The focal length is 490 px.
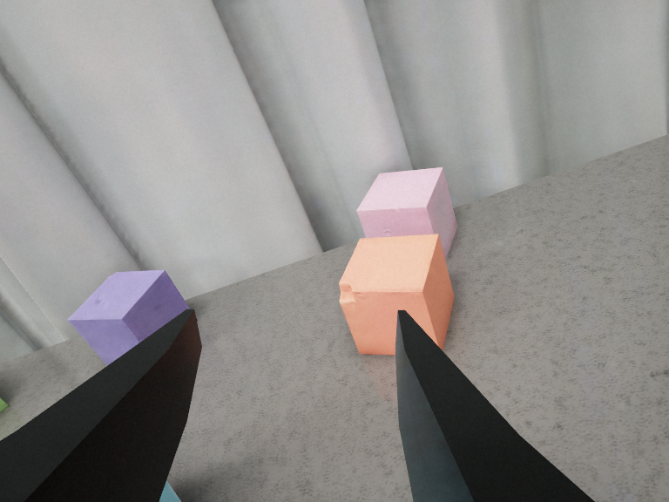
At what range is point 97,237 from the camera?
45.4cm

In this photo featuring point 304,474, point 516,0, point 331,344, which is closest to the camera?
point 304,474

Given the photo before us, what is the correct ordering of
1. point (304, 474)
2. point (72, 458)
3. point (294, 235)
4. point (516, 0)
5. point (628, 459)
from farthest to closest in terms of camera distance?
point (294, 235), point (516, 0), point (304, 474), point (628, 459), point (72, 458)

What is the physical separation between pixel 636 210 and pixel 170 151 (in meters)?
0.382

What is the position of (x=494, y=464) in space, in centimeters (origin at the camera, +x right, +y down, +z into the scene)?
(1.9, 2.5, 5.8)

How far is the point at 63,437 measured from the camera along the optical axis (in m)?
0.064

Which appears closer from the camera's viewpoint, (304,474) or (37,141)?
(304,474)

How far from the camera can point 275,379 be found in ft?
1.190

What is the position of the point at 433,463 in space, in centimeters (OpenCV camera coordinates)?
(1.4, 3.0, 6.9)

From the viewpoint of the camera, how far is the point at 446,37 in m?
0.409

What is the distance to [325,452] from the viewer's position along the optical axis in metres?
0.299

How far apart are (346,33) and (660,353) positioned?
308 mm

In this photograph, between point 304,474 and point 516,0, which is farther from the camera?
point 516,0

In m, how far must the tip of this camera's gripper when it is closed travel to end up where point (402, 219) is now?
0.294

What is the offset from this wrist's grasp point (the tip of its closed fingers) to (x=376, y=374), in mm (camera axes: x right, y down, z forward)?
(37, 67, 234)

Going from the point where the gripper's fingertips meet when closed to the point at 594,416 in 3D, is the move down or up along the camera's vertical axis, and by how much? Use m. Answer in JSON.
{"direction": "down", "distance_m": 0.072}

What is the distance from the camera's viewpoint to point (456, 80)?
42.9 cm

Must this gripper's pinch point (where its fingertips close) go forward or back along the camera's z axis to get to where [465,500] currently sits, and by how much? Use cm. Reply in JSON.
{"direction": "back", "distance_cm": 4.5}

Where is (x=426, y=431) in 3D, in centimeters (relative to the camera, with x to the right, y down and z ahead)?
(1.4, 2.6, 7.1)

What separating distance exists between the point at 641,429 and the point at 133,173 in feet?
1.340

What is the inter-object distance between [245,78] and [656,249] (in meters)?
0.338

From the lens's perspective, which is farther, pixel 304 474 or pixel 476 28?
pixel 476 28

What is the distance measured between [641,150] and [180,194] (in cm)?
42.3

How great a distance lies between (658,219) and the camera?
14.40 inches

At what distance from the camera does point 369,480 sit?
0.275 metres

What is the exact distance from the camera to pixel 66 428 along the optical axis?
6.6 cm

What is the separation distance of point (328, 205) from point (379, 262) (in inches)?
7.19
